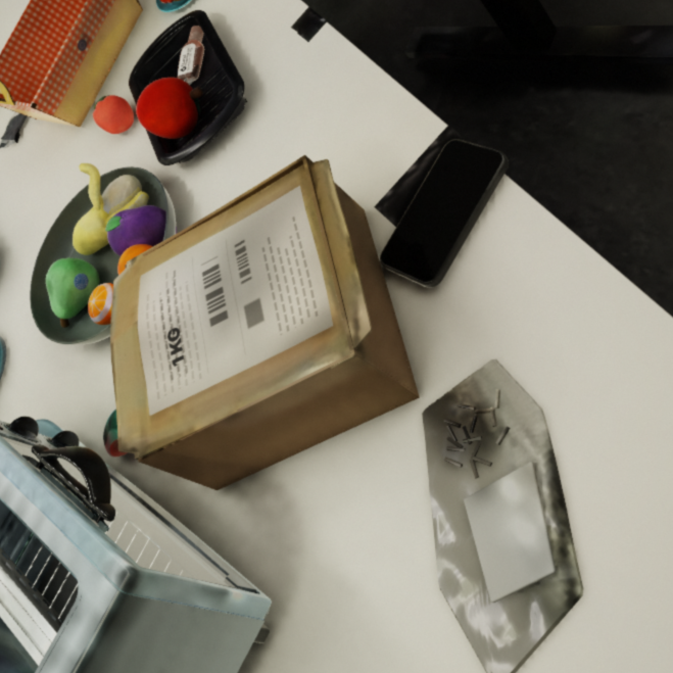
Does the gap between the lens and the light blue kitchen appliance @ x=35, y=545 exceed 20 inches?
yes
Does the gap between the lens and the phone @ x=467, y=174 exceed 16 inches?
yes
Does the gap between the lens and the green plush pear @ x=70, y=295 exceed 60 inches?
no
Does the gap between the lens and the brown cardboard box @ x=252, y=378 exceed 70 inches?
no
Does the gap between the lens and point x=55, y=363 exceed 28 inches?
yes
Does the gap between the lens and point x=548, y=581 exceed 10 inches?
yes
